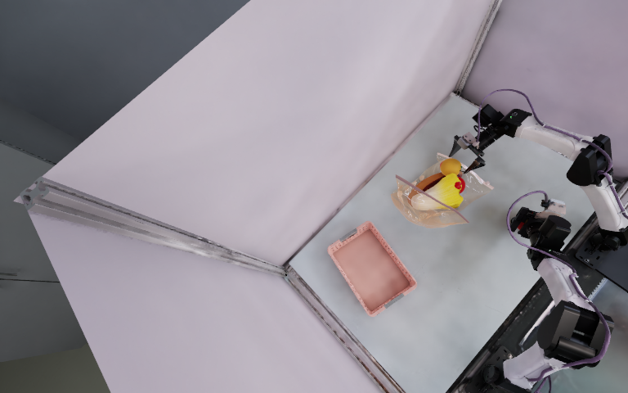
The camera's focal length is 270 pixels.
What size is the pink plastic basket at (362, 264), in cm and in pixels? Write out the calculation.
True span ≈ 29.4 cm
Opposite edges: (348, 233), (394, 302)
Span in pixels = sqrt((394 - 348)^2 + (302 - 233)^2) = 83 px
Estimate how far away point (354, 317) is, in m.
1.05
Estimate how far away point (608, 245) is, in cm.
89.9
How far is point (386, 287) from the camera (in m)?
1.06
